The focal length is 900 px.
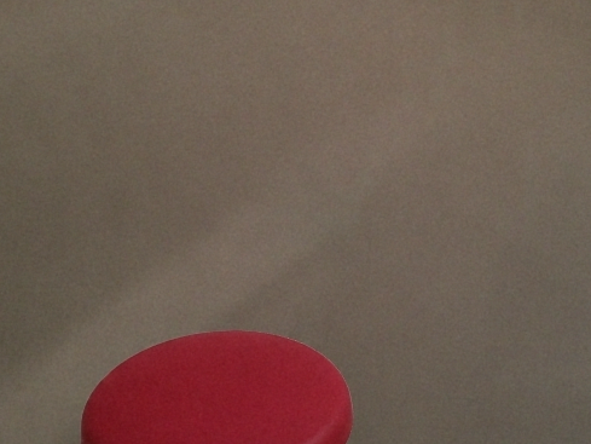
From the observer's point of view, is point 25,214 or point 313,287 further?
point 25,214

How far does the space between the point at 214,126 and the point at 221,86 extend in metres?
0.020

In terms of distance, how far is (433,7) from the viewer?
35.8 centimetres

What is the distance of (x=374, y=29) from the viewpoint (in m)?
0.351

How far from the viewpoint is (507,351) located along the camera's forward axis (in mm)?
267

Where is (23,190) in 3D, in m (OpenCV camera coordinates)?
(-0.093, -0.011, 0.311)

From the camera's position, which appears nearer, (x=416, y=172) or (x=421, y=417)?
(x=421, y=417)

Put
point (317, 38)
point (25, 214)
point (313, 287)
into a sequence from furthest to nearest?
point (317, 38) → point (25, 214) → point (313, 287)

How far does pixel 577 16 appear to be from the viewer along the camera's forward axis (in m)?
0.352

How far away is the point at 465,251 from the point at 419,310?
2.7 centimetres

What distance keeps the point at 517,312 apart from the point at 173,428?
0.583 feet

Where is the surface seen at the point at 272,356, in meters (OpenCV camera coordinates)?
(-0.003, 0.020, 0.134)

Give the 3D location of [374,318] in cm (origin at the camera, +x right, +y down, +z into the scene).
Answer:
(2.4, 3.0, 27.6)

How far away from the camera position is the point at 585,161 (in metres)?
0.309

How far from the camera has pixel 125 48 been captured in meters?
0.350

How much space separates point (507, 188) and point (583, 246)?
32 millimetres

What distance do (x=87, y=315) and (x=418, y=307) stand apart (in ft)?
0.335

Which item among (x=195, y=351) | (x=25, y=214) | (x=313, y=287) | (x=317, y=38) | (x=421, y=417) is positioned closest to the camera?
(x=195, y=351)

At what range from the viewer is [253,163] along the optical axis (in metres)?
0.314

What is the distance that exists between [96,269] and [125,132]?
0.058 metres

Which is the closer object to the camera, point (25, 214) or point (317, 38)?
point (25, 214)

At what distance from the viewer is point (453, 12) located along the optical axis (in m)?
0.355

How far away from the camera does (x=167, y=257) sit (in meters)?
0.292
